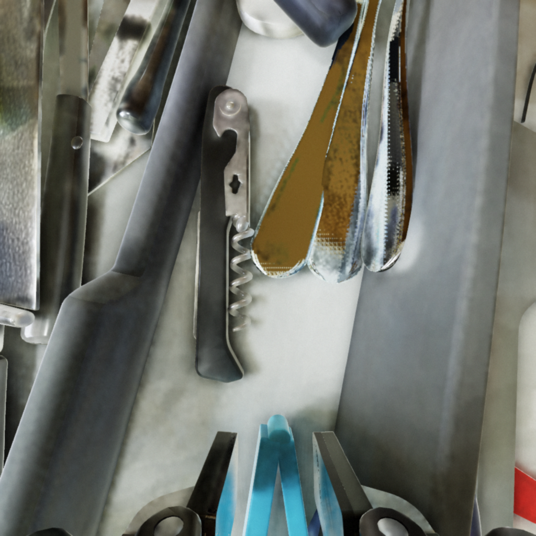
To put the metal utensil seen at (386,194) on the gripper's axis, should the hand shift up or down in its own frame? up
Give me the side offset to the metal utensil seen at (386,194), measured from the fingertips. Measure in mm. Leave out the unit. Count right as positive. 46
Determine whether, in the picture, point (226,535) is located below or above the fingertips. below
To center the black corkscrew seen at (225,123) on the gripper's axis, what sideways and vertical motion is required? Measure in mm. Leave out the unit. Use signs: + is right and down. [-21, -130]
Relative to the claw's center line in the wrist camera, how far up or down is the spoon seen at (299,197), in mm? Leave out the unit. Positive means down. -100
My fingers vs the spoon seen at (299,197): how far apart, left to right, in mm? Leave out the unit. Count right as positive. 11
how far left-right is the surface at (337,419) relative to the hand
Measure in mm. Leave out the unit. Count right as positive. 26
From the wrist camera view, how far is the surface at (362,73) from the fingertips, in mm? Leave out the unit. 159
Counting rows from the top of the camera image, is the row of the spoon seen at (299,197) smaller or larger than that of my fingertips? smaller
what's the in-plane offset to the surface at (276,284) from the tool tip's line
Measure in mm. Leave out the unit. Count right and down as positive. [1, -62]
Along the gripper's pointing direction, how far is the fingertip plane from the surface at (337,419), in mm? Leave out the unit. 17
